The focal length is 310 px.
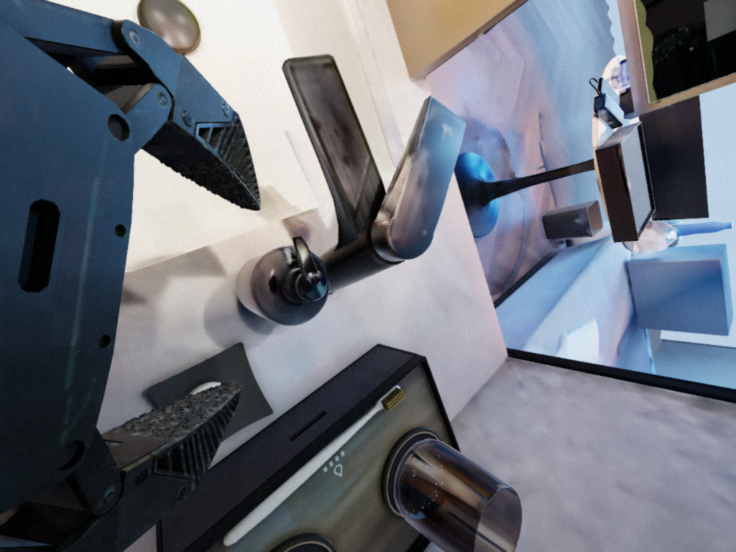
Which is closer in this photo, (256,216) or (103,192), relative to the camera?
(103,192)

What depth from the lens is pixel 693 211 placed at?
109.5cm

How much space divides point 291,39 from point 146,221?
349 mm

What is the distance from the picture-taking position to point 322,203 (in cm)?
40.8

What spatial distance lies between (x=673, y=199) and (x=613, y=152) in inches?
14.88

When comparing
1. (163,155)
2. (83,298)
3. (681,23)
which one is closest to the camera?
(83,298)

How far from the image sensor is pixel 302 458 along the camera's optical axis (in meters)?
0.260

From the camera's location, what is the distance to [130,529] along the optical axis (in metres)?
0.094

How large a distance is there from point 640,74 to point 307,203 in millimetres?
355

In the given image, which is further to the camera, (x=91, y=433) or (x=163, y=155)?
(x=163, y=155)

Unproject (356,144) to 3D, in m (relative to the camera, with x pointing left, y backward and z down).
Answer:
(0.008, -0.239, -0.100)

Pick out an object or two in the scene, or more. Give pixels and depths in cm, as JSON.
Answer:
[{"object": "transparent glass", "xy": [467, 500], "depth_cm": 25.2}, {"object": "black tap", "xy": [323, 83], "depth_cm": 22.2}, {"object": "white toothbrush", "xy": [269, 504], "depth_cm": 23.9}, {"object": "dark tap lever", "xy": [429, 136], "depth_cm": 21.9}, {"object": "black soap dispenser", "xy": [267, 293], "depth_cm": 24.1}]

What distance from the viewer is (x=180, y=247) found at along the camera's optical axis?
324 mm

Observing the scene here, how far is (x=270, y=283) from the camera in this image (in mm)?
241

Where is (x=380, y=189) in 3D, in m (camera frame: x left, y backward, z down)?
(-0.010, -0.253, -0.070)

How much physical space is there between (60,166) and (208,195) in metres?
0.359

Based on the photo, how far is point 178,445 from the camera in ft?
0.368

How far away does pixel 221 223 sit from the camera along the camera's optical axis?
360 millimetres
